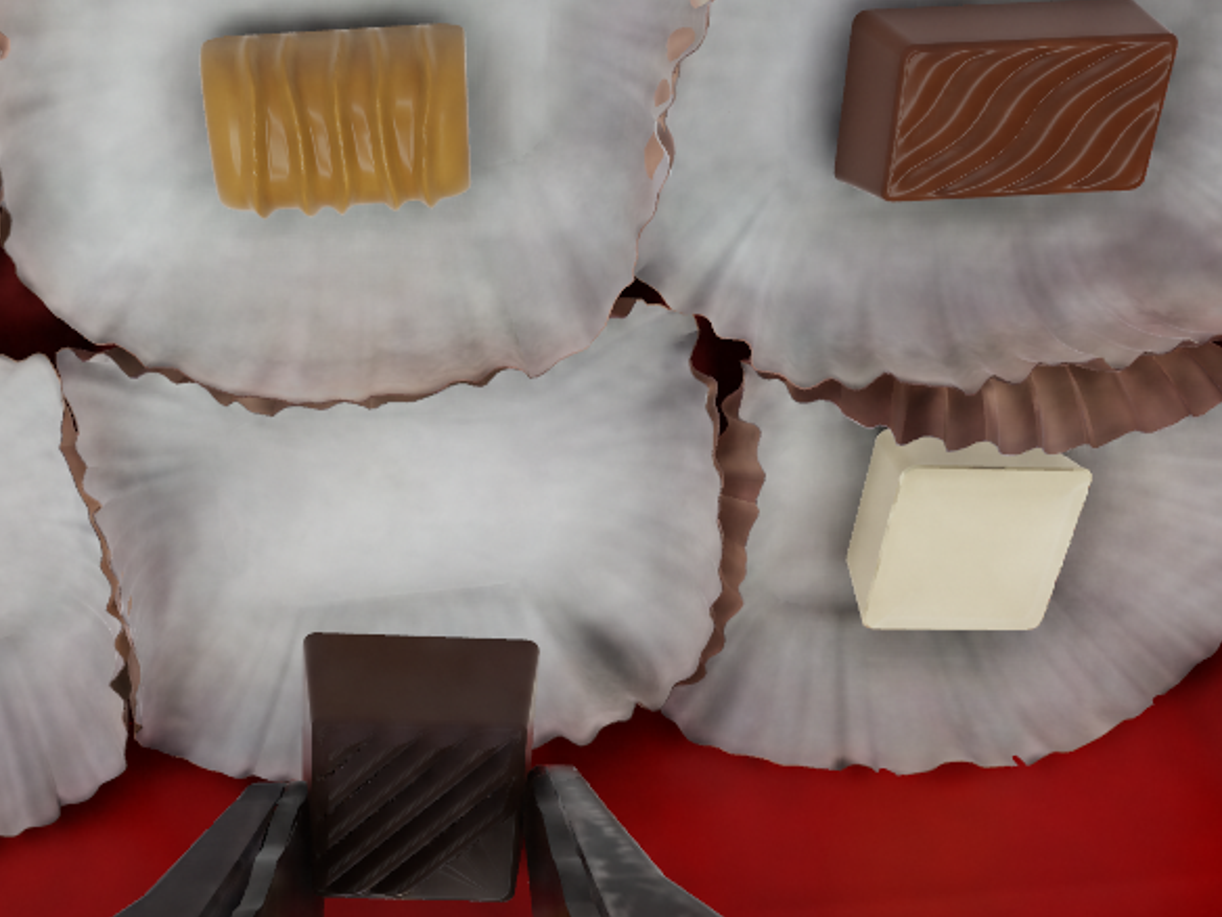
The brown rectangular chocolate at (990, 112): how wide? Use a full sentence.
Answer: Measured across, the brown rectangular chocolate at (990, 112) comes to 2.3 cm.
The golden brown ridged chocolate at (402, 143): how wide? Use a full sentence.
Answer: Measured across, the golden brown ridged chocolate at (402, 143) comes to 3.0 cm.
